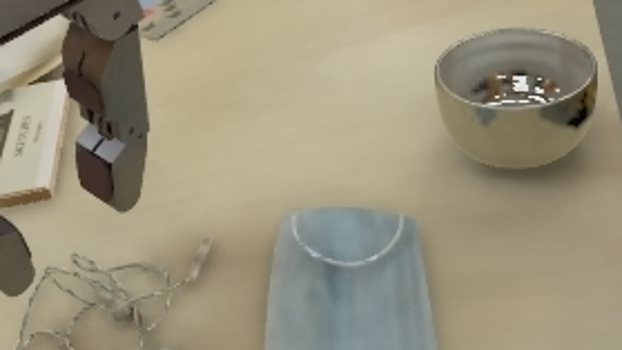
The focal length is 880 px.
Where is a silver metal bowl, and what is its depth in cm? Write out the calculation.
Pixel: (491, 108)
Edge pixels: (437, 98), (594, 98)
Apparent span = 594 - 437 = 157 px
Real span ~ 10.4 cm
Depth = focal length * real span / apparent span = 880 * 10.4 / 157 = 58.3 cm
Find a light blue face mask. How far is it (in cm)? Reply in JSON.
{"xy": [362, 284], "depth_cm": 52.6}
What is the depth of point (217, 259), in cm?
57.4
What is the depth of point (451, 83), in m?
0.64
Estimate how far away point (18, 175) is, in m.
0.67
